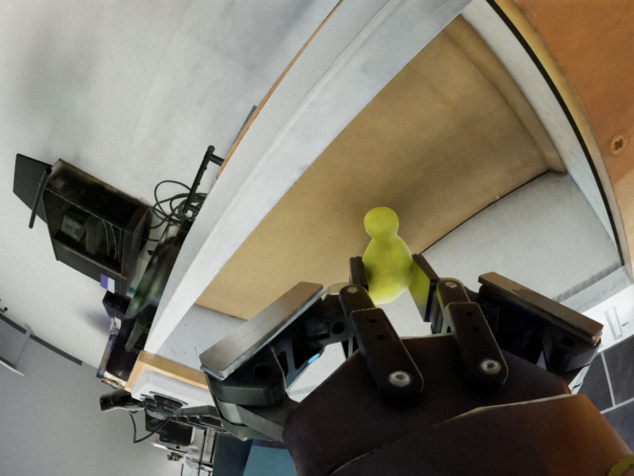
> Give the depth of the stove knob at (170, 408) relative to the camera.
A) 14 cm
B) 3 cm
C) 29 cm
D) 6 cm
C
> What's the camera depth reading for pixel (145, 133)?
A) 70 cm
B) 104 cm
A
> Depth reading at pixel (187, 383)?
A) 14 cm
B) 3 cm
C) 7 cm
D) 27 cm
D
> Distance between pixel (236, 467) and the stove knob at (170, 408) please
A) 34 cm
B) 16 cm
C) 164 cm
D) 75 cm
A
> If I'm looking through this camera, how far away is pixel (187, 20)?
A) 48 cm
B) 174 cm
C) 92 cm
A
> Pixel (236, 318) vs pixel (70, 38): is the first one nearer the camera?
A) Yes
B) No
A
